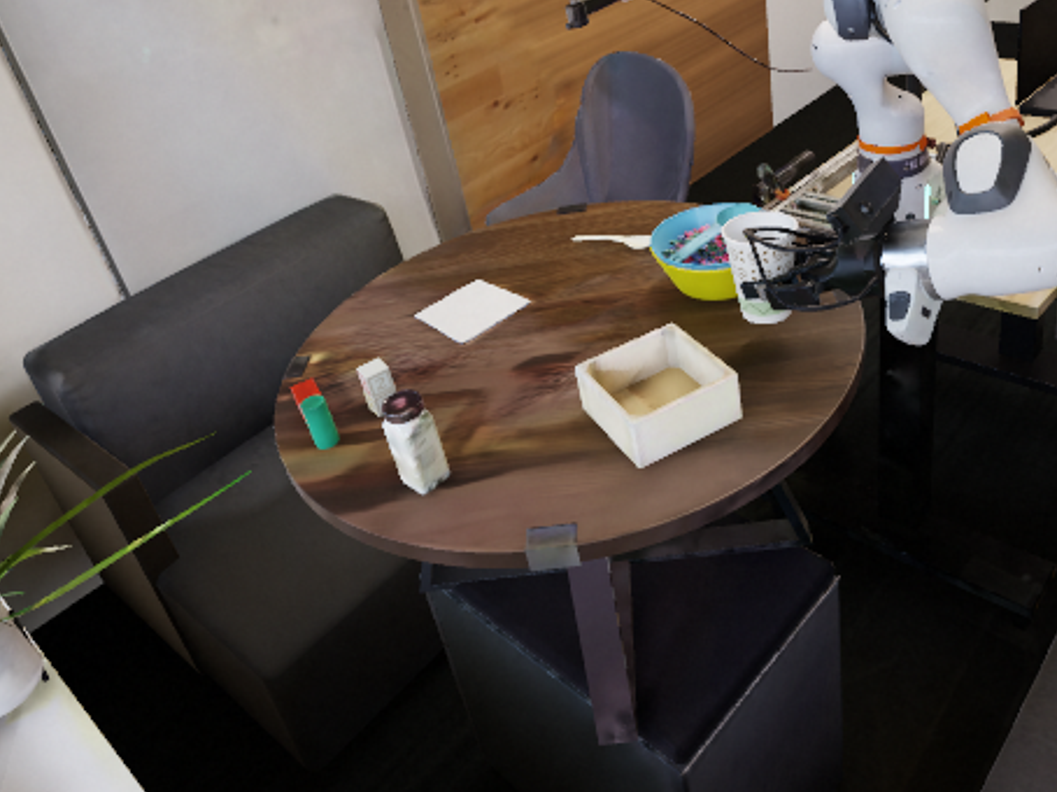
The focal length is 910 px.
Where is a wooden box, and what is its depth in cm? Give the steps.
Location: (701, 392)
Edge pixels: (596, 423), (721, 361)
Apparent size = sqrt((721 - 596)**2 + (423 - 361)**2) = 140 px
Real size ~ 15.6 cm
Distance from the camera = focal length * real size / apparent size = 910 * 15.6 / 140 = 101.4 cm
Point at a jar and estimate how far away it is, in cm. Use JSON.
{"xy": [415, 471], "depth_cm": 95.0}
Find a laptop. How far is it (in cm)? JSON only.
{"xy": [1051, 99], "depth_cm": 205.0}
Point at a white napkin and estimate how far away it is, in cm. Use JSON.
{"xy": [464, 320], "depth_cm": 126.2}
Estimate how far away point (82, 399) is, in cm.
194.5
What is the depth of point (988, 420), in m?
2.429
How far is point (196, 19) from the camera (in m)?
2.240
